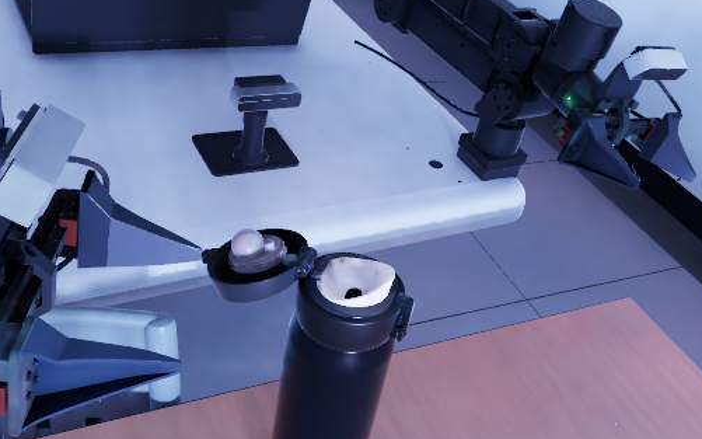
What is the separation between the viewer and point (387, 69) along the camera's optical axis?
117.3cm

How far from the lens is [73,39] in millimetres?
1008

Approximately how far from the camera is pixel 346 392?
44.5 centimetres

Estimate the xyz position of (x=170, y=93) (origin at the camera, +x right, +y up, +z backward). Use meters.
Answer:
(-0.235, 0.165, -0.993)

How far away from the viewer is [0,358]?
1.174 feet

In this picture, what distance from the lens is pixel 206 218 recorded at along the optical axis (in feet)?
2.641

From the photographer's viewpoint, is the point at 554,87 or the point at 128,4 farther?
the point at 128,4

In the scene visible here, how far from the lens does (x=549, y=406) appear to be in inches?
26.10

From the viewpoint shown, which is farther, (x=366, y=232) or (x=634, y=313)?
(x=366, y=232)

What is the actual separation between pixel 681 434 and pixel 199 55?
79.9 centimetres

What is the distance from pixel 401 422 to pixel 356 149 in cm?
43.4

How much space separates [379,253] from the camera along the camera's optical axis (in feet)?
6.614

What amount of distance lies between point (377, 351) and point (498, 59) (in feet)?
1.823

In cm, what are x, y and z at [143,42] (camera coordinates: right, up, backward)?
(-28.7, 24.6, -105.8)

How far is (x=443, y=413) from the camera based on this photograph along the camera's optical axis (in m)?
0.638

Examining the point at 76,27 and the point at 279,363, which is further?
the point at 279,363

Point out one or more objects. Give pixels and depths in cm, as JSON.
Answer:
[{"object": "black insulated cup", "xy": [329, 320], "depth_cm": 41.6}]

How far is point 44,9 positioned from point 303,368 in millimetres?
712
